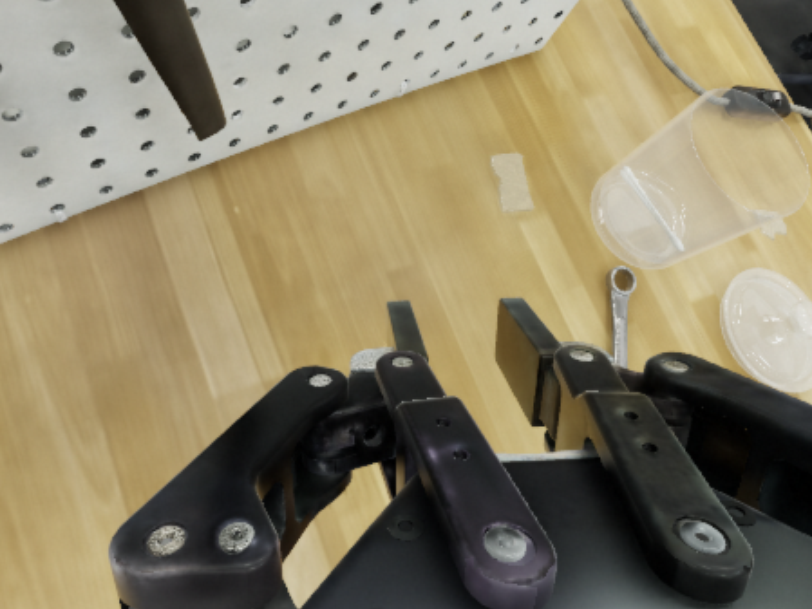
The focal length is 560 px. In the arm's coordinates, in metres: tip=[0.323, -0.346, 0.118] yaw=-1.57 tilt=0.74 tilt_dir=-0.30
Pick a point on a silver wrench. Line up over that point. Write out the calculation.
Silver wrench: at (621, 318)
Where the gripper would land: (336, 399)
Gap right in the picture ~ 0.197 m
Gap up in the picture ~ 0.053 m
Picture right, in the arm's axes = (cos(yaw), sin(yaw)) = (cos(-1.57), sin(-1.57)) = (0.001, -1.000)
Picture up, in the arm's axes = (-sin(yaw), cos(yaw)) = (1.000, 0.001)
Move = gap right * picture right + gap up * picture up = 0.197 * (0.001, -1.000) + 0.053 * (1.000, 0.001) = (0.053, -0.197) m
Target = tip + move = (0.323, -0.346) + (0.053, -0.197) = (0.376, -0.543) m
Length of the move = sqrt(0.053**2 + (-0.197)**2) = 0.204 m
Lined up to begin with (within 0.02 m)? 0.204 >= 0.02, so no
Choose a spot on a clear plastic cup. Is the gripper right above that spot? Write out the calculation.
Clear plastic cup: at (717, 196)
Where the gripper would land: (336, 399)
Gap right in the picture ~ 0.200 m
Gap up in the picture ~ 0.100 m
Picture right, in the arm's axes = (cos(yaw), sin(yaw)) = (cos(-1.57), sin(-1.57)) = (0.001, -1.000)
Picture up, in the arm's axes = (-sin(yaw), cos(yaw)) = (1.000, 0.001)
Move = gap right * picture right + gap up * picture up = 0.200 * (0.001, -1.000) + 0.100 * (1.000, 0.001) = (0.100, -0.200) m
Target = tip + move = (0.323, -0.346) + (0.100, -0.200) = (0.423, -0.546) m
Length of the move = sqrt(0.100**2 + (-0.200)**2) = 0.224 m
Lined up (within 0.02 m)? 0.224 >= 0.02, so no
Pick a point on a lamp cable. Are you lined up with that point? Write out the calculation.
Lamp cable: at (624, 0)
Where the gripper would land: (336, 399)
Gap right in the picture ~ 0.243 m
Gap up in the picture ~ 0.317 m
Picture right, in the arm's axes = (cos(yaw), sin(yaw)) = (cos(-1.57), sin(-1.57)) = (0.001, -1.000)
Picture up, in the arm's axes = (-sin(yaw), cos(yaw)) = (1.000, 0.001)
Move = gap right * picture right + gap up * picture up = 0.243 * (0.001, -1.000) + 0.317 * (1.000, 0.001) = (0.317, -0.243) m
Target = tip + move = (0.323, -0.346) + (0.317, -0.243) = (0.640, -0.589) m
Length of the move = sqrt(0.317**2 + (-0.243)**2) = 0.399 m
Lined up (within 0.02 m)? 0.399 >= 0.02, so no
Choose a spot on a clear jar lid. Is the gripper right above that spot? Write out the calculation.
Clear jar lid: at (756, 322)
Where the gripper would land: (336, 399)
Gap right in the picture ~ 0.305 m
Gap up in the picture ~ 0.052 m
Picture right, in the arm's axes = (cos(yaw), sin(yaw)) = (cos(-1.57), sin(-1.57)) = (0.001, -1.000)
Picture up, in the arm's axes = (-sin(yaw), cos(yaw)) = (1.000, 0.001)
Move = gap right * picture right + gap up * picture up = 0.305 * (0.001, -1.000) + 0.052 * (1.000, 0.001) = (0.052, -0.305) m
Target = tip + move = (0.323, -0.346) + (0.052, -0.305) = (0.375, -0.651) m
Length of the move = sqrt(0.052**2 + (-0.305)**2) = 0.309 m
Lined up (within 0.02 m)? 0.309 >= 0.02, so no
